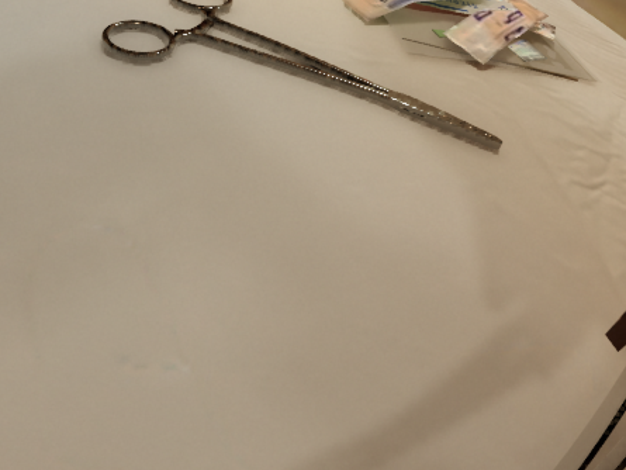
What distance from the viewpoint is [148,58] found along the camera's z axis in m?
0.175

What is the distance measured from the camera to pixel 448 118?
18.7cm

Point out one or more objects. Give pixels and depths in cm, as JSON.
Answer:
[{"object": "long steel clamp", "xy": [403, 100], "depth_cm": 18.8}, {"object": "clear plastic packet", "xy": [525, 56], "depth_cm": 24.5}, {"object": "flat rectangular packet", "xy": [491, 20], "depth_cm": 24.5}]

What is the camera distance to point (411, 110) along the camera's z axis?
188 millimetres

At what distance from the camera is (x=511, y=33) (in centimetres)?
24.3

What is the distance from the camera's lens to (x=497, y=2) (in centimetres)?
27.3

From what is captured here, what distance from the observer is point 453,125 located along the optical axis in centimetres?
18.6

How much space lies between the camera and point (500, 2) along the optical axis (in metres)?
0.264

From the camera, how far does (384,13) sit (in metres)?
0.234
